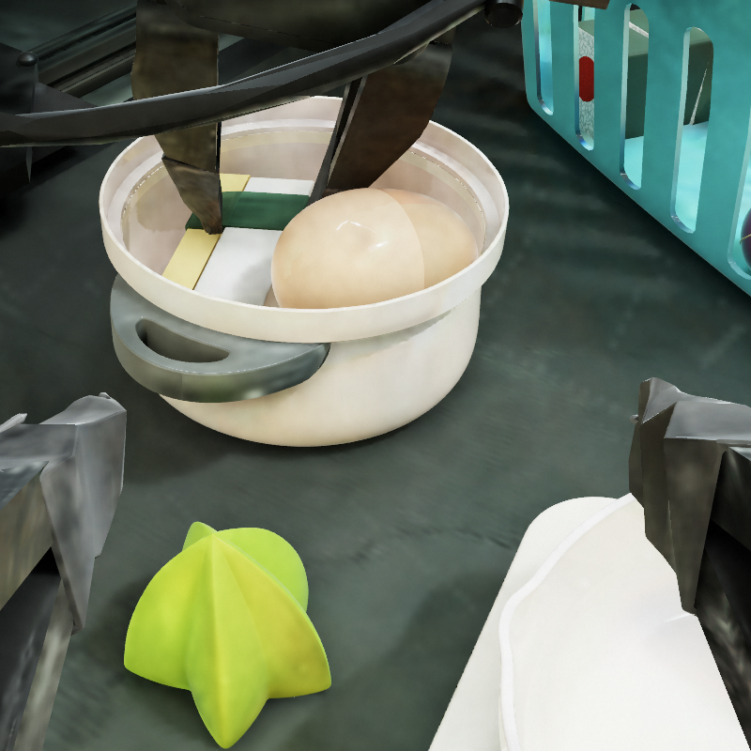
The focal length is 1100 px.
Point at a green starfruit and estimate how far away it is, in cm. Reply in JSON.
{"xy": [188, 619], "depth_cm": 23.8}
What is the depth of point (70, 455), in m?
0.125
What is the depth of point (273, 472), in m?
0.305
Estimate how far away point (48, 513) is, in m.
0.123
